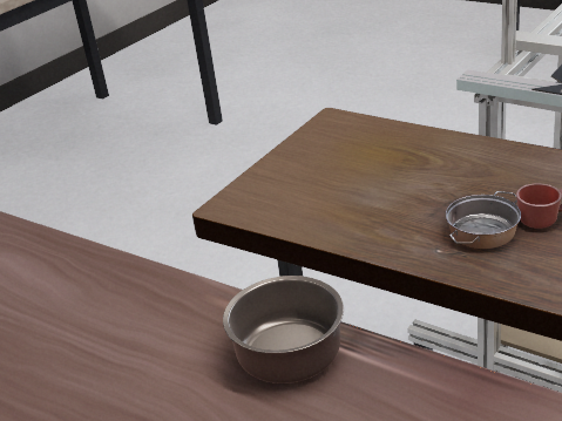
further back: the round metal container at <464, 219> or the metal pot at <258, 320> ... the round metal container
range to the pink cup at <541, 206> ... 113.2 centimeters
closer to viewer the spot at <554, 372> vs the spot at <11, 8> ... the spot at <554, 372>
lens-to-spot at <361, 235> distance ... 120.0 centimeters
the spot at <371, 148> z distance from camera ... 141.2 centimeters
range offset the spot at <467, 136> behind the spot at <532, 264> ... 31.1 centimeters
